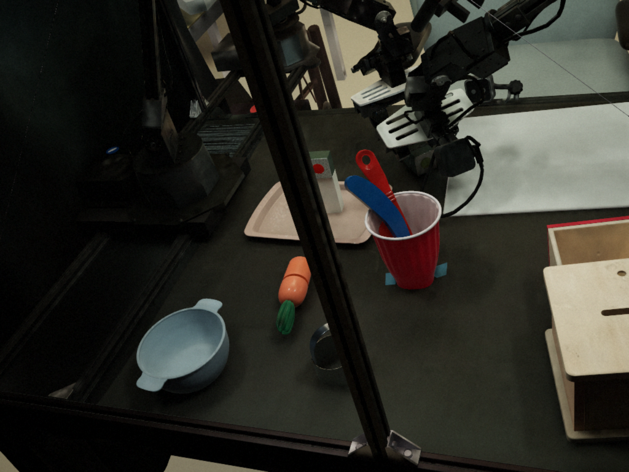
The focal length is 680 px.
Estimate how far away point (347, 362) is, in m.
0.611
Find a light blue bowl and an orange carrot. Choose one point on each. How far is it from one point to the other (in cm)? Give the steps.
Light blue bowl: at (195, 350), depth ≈ 92.7 cm
Orange carrot: at (298, 288), depth ≈ 92.7 cm
Gap in the image plane ≈ 16.5 cm
Depth gap = 92.7 - 92.7 = 0.0 cm
Distance = sqrt(gap in the image plane^2 + depth gap^2) = sqrt(16.5^2 + 0.0^2) = 16.5 cm
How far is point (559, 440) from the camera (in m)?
0.699
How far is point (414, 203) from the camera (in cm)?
90.8
